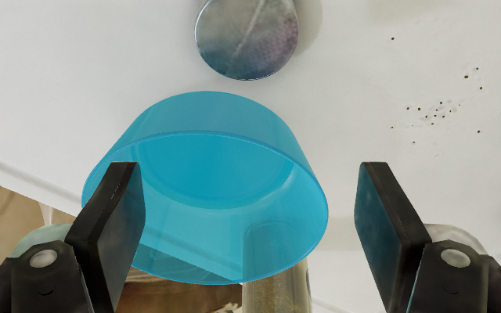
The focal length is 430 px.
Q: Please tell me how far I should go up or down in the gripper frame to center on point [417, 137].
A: 3.7 centimetres down
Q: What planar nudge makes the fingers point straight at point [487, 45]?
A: 11.0 centimetres to the right and 1.8 centimetres up
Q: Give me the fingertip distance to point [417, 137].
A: Approx. 14.4 centimetres
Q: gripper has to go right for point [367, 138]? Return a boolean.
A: True
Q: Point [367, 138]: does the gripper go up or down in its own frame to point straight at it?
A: Down
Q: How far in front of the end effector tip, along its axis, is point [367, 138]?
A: Approx. 10.5 centimetres
